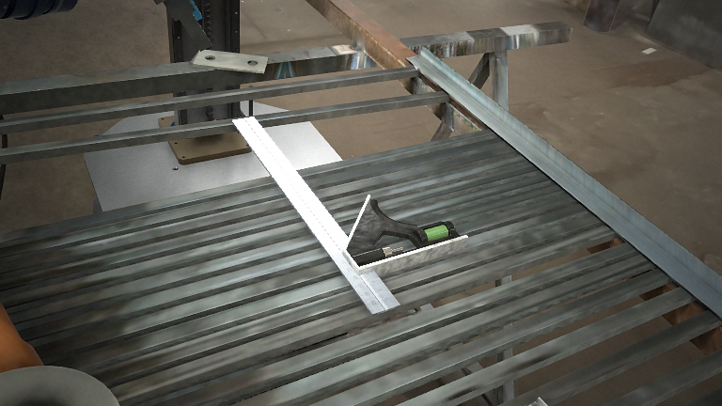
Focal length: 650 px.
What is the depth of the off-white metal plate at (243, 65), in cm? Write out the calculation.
Real size ≈ 10.1 cm
Edges: (193, 57), (266, 64)
Apparent size = √((266 − 193)² + (64 − 57)²) = 73 px
Distance from the camera = focal length × real size / apparent size = 650 × 10.1 / 73 = 89.9 cm
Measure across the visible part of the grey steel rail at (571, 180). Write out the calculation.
Real size ≈ 3.0 cm
Edges: (563, 190), (581, 168)
Apparent size = √((581 − 563)² + (190 − 168)²) = 28 px
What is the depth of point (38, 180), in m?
1.965
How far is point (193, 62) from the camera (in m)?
0.891
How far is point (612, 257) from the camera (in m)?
0.589
